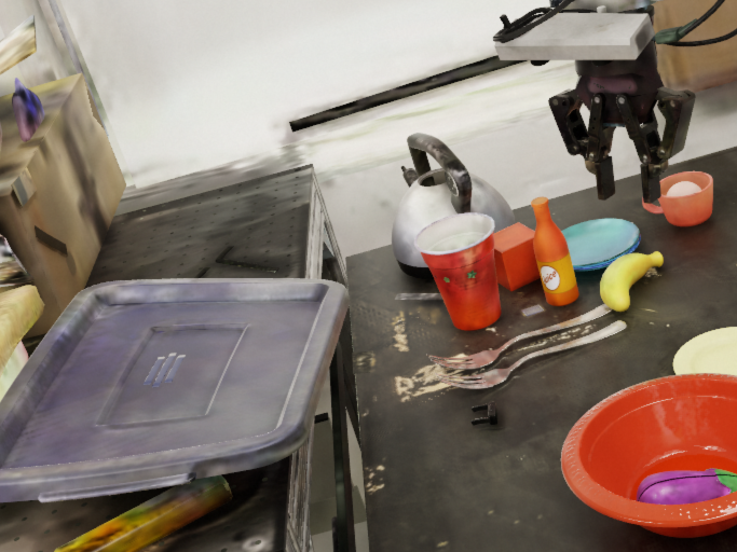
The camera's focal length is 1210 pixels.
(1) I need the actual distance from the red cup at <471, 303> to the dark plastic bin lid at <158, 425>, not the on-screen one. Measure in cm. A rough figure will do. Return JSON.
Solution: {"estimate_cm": 37}
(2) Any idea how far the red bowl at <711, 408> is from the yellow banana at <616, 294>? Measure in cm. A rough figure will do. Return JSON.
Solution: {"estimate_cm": 23}
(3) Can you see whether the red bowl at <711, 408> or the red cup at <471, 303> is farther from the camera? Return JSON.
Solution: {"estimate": "red cup"}
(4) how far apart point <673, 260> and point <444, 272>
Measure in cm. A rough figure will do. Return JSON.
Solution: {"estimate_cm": 24}
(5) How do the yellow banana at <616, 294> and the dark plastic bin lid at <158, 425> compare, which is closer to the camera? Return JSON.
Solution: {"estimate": "dark plastic bin lid"}
